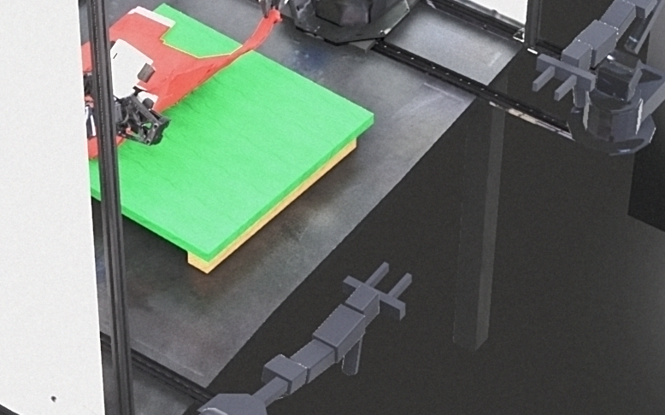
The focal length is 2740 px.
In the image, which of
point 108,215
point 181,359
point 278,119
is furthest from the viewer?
point 278,119

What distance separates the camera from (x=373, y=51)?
15.691 ft

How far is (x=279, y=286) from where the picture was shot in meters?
4.36

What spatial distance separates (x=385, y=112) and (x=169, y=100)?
0.43 meters

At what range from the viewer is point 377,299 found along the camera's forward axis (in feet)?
12.95

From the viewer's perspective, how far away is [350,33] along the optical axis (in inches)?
187.84

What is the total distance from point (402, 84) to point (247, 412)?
3.675 ft

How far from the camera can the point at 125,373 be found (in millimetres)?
3946

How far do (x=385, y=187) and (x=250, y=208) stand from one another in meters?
0.27

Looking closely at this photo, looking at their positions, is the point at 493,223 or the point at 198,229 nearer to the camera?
the point at 198,229

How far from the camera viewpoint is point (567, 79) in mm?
4324

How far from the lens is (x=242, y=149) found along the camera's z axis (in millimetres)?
4488

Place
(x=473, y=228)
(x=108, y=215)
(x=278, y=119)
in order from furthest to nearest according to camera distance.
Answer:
(x=473, y=228) > (x=278, y=119) > (x=108, y=215)

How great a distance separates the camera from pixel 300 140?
177.36 inches

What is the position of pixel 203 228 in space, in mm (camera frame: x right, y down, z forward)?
(-206, 33, 4350)

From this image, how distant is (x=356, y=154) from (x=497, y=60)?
34.9 cm

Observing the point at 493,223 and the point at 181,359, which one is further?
the point at 493,223

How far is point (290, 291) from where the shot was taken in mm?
4351

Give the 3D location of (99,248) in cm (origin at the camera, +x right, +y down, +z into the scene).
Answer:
(-37.5, 6.5, 441.7)

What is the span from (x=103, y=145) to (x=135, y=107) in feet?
1.78

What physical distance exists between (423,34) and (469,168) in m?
0.30

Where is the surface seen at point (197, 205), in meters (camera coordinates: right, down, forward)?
(-0.217, -0.003, 4.389)

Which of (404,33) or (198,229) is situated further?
(404,33)
